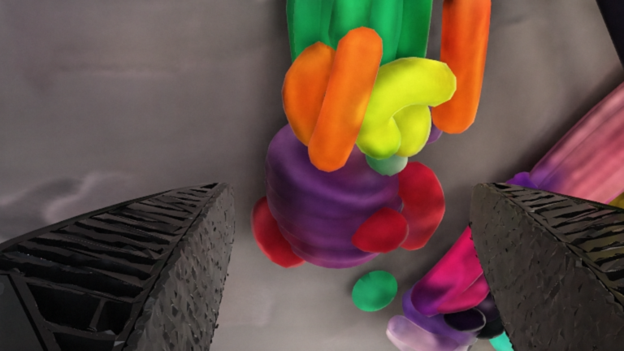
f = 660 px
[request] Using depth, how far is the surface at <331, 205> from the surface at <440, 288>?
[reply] 4.8 cm.
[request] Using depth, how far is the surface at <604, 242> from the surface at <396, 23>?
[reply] 4.8 cm.
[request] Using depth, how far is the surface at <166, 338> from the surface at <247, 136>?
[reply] 7.0 cm.
